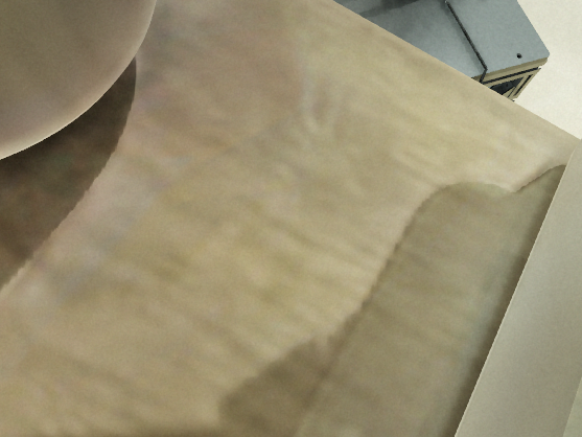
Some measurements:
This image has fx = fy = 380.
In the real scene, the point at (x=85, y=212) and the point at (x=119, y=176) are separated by 1.4 cm, point to point.
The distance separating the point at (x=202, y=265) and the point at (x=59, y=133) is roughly 5.8 cm.
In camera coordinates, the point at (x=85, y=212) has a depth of 12.2 cm.
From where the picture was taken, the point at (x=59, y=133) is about 13.1 cm away.
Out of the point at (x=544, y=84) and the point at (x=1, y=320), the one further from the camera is the point at (x=544, y=84).
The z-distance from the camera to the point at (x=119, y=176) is 12.6 cm.
